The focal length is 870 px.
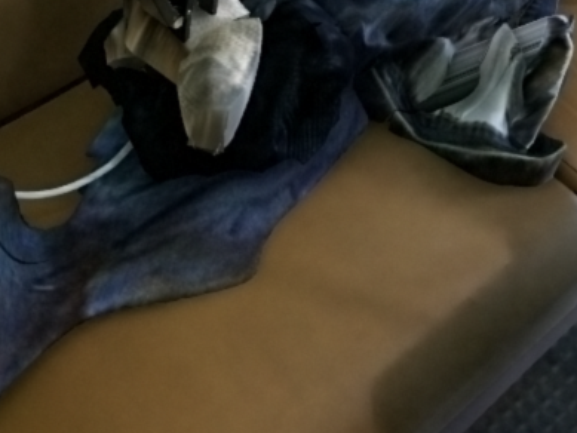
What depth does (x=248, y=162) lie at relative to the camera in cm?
77.7

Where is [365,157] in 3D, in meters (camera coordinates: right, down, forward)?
(0.073, -0.056, 0.831)

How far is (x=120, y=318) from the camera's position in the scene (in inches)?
28.84

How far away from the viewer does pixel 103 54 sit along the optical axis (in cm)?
85.2

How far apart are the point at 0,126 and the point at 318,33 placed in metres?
0.377

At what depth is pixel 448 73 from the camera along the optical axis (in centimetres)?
87.0

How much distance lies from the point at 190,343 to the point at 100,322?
0.267 feet

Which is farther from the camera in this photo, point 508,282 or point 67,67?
point 67,67

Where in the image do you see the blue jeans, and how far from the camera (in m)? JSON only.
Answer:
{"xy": [467, 60], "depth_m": 0.864}

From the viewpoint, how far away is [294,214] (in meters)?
0.790

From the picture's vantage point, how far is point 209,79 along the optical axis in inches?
27.39

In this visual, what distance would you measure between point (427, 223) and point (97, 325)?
306 mm

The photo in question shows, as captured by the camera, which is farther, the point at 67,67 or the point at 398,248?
the point at 67,67

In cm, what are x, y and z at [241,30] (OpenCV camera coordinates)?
(-4.1, -15.9, 74.9)

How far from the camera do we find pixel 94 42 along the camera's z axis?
2.816 ft

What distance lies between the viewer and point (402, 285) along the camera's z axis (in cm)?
75.9

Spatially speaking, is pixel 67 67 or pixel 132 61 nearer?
pixel 132 61

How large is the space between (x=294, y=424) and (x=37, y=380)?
208 mm
